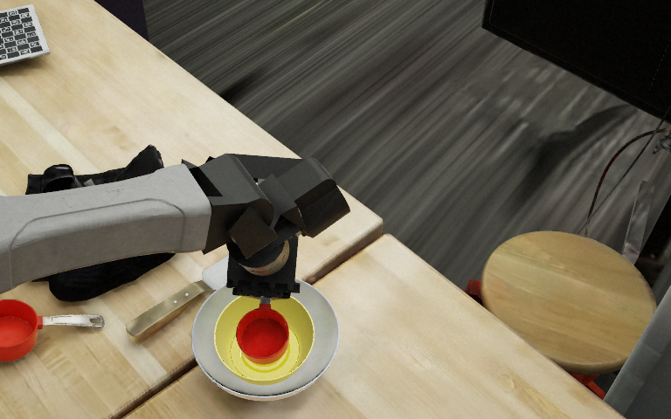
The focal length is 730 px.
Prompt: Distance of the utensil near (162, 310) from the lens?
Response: 94.5 cm

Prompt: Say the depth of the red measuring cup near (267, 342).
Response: 87.8 cm

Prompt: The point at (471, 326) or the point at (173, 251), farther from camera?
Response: the point at (471, 326)

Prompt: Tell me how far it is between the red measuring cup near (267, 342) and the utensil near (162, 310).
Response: 16.0 cm

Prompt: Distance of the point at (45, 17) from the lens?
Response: 144.2 cm

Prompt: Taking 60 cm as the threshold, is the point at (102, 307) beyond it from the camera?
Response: yes

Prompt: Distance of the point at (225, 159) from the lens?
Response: 65.7 cm

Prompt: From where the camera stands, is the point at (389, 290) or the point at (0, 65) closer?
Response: the point at (389, 290)

